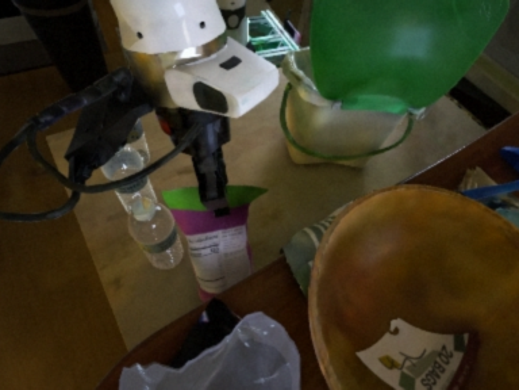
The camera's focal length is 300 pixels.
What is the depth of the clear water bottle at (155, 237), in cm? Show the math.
Physical size ≈ 5.7 cm
Edges: (139, 245), (176, 228)
Size in the image = √((176 - 139)² + (245 - 228)²) = 41 px
Depth = focal length × physical size / size in the image = 300 × 5.7 / 41 = 41.7 cm
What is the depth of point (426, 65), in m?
0.44
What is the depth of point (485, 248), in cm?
36.9
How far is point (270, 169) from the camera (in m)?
0.70
